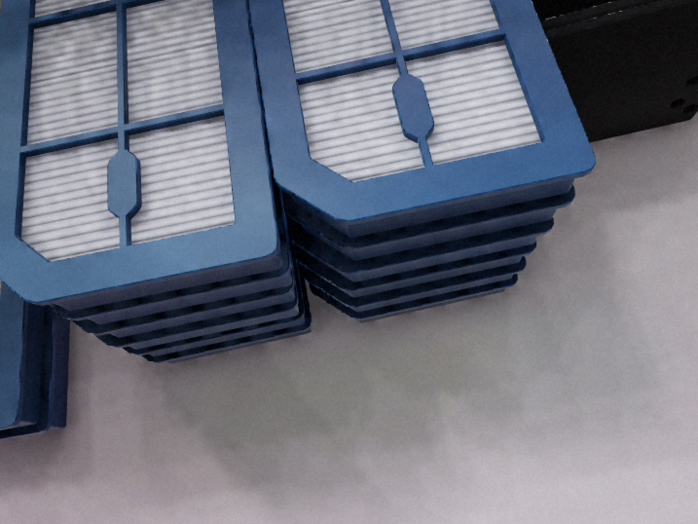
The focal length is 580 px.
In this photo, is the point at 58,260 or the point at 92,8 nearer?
the point at 58,260

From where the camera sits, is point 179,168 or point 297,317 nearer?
point 179,168

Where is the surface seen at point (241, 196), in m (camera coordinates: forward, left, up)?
(0.161, 0.030, 0.019)

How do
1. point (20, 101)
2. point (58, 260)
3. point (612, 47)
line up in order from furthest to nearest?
point (612, 47) > point (20, 101) > point (58, 260)

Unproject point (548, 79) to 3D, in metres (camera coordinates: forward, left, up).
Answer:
(0.163, -0.057, 0.052)

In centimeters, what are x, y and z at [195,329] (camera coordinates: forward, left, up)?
(20.9, 5.5, -2.4)

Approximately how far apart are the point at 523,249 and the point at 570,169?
0.057 metres

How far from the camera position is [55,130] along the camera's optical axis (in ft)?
0.591

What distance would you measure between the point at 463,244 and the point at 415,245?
0.016 metres

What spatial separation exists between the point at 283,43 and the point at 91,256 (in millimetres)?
86

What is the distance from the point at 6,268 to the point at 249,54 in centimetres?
9.5

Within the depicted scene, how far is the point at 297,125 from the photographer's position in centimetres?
16.7

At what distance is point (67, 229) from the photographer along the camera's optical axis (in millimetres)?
168

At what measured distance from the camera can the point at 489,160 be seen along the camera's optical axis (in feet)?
0.513

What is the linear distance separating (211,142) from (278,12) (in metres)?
0.050

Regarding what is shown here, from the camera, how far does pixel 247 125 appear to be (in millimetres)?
168

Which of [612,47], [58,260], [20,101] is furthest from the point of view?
[612,47]

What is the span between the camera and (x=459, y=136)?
0.164 m

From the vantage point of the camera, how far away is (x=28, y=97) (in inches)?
7.23

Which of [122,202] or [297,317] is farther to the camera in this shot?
[297,317]

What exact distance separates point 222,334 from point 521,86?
14.1 centimetres

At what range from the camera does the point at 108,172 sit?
0.168 m

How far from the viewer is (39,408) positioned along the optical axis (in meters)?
0.244
